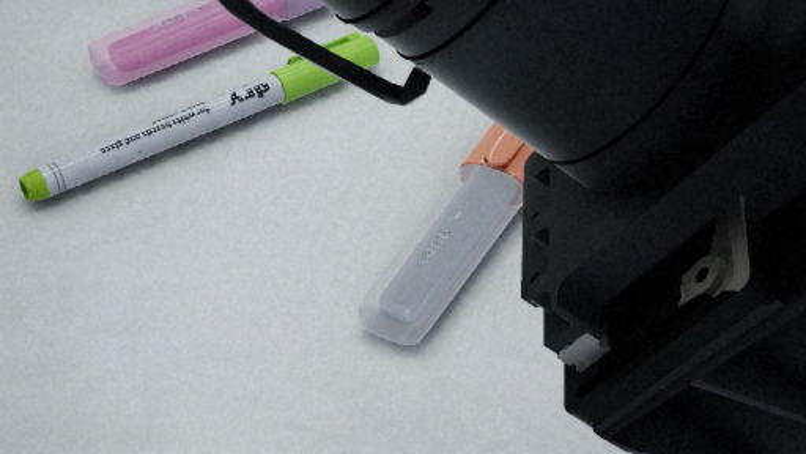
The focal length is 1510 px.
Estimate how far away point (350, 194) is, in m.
0.52
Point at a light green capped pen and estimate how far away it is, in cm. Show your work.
Pixel: (76, 171)
Endpoints: (22, 190), (281, 86)
Size in the image = √((281 - 22)² + (190 - 86)²) = 279 px
Physical size ≈ 10.2 cm
Distance = focal length × physical size / size in the image = 1510 × 10.2 / 279 = 55.2 cm
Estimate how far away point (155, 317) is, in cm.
47.8
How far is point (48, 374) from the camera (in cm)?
45.9
